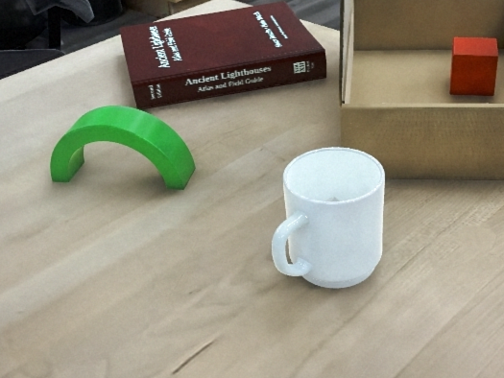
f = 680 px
(1) How wide is the red cube block at 473,77, so I know how far to open the claw? Roughly is fine.
Solution: approx. 0.05 metres
(2) How far is the green arch block at 138,135 from me, looking through this camera? Roughly is fine.
Solution: approx. 0.65 metres
(3) For a two-finger grasp, how wide is the white mug? Roughly is fine.
Solution: approx. 0.07 metres
(4) what length is the white mug
Roughly is fine.
Solution: approx. 0.11 metres
